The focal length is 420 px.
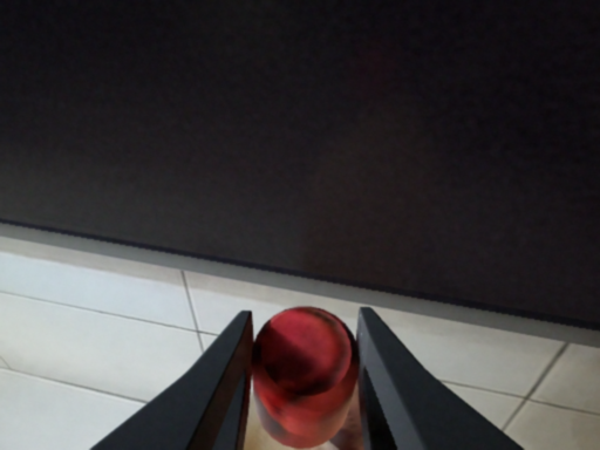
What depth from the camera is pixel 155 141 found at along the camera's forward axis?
7.83 inches

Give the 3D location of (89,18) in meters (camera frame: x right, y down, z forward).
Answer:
(-0.082, -0.081, 0.165)

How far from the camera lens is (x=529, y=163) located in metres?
0.165

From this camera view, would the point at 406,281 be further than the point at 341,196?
Yes

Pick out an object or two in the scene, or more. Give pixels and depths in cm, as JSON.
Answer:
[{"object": "black rectangular box", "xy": [339, 288], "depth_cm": 24.7}]

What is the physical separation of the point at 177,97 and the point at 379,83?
85 mm

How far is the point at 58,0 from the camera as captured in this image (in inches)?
6.43

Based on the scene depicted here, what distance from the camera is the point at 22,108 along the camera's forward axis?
0.668 feet

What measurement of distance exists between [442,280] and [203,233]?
130mm

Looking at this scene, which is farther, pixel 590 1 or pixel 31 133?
pixel 31 133

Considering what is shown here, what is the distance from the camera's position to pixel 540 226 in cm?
18.3

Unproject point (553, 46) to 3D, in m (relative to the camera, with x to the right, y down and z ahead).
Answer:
(0.082, -0.057, 0.136)

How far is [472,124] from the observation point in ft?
0.523

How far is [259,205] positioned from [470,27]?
11.9cm

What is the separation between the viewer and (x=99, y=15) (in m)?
0.164

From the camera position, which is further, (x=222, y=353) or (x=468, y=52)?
(x=468, y=52)

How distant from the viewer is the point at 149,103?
0.186 meters

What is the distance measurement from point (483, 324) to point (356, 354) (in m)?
0.172
